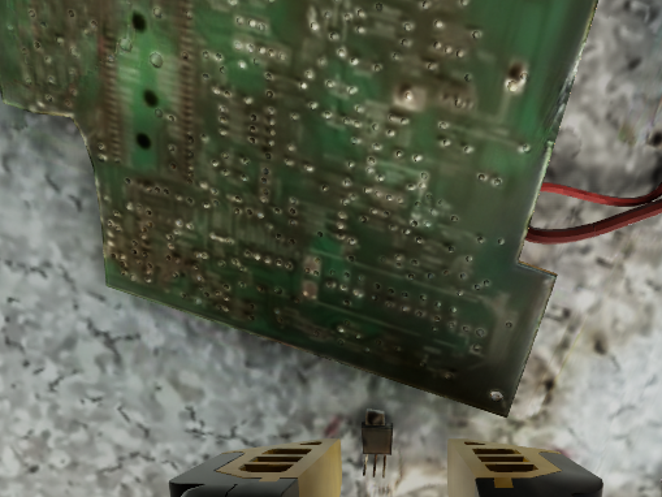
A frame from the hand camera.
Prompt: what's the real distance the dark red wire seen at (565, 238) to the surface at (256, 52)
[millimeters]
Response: around 85 millimeters

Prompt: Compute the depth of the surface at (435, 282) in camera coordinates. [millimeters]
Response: around 166 millimeters

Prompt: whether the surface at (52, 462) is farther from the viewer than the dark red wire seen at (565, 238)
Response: yes

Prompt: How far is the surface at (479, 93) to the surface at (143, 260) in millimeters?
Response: around 99 millimeters

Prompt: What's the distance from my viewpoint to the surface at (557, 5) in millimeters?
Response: around 131 millimeters

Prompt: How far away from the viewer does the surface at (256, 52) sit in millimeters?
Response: around 158 millimeters

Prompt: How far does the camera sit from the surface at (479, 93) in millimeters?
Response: around 143 millimeters

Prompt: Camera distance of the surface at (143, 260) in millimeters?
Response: around 196 millimeters

